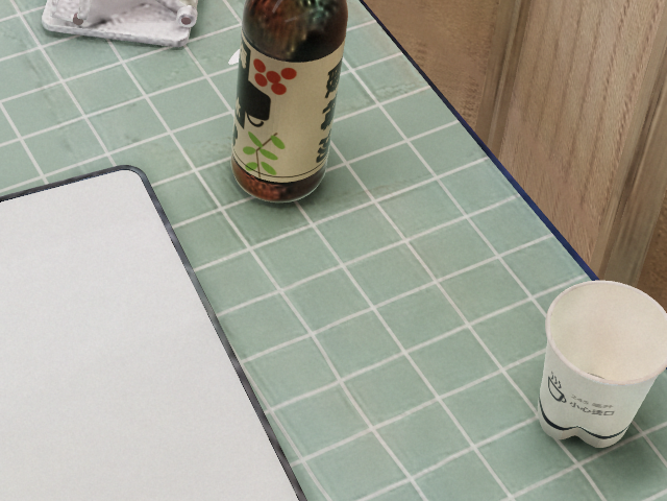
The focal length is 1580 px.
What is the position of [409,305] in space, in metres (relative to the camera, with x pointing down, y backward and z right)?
(0.034, -0.974, 0.047)

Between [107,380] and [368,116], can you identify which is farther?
[368,116]

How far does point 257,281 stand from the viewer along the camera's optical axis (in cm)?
97.8

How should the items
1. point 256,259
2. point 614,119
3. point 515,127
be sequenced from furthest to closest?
point 515,127 → point 614,119 → point 256,259

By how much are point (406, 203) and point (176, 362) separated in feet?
0.648

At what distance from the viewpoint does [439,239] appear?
1.010 m

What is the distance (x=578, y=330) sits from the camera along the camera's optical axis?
91.4cm

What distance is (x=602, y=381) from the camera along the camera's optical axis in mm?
843

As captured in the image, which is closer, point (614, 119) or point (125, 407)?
point (125, 407)

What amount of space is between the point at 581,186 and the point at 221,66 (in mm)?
446

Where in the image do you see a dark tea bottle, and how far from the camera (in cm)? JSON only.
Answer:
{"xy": [282, 97], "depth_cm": 94.7}

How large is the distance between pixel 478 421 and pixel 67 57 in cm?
39.8

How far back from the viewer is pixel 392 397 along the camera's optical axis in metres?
0.928

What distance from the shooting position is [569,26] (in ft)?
4.782

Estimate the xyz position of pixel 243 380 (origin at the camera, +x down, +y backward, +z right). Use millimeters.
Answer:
(76, -923, -53)

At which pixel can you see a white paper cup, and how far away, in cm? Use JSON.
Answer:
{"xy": [594, 344], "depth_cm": 92.4}

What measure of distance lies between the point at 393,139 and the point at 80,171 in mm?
210

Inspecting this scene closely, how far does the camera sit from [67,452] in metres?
0.885

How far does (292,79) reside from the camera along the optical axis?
93.6 cm
